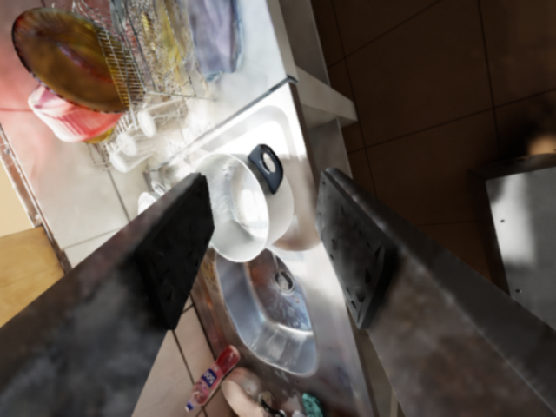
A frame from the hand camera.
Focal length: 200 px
What's the distance to the drinking glass at <150, 122> from the camera position?
[A] 74 cm [B] 35 cm
-> [B]
What's the distance to the white pot at <253, 187> from the camera position?
[A] 48 cm [B] 162 cm [C] 297 cm [D] 88 cm
-> [A]
What's the distance to the lavender cloth at <212, 27> from the camera position?
[A] 38 cm [B] 56 cm [C] 81 cm
-> [A]
What's the distance to the red dish soap bottle at <206, 387> from the camera position?
[A] 61 cm [B] 31 cm [C] 16 cm [D] 118 cm
-> [A]
What's the distance to pixel <43, 254> from the camera position?
[A] 46 cm [B] 14 cm [C] 26 cm [D] 82 cm
-> [A]
What's the distance to the steel sink basin at <277, 339> from the camera position?
[A] 120 cm [B] 74 cm
-> [B]
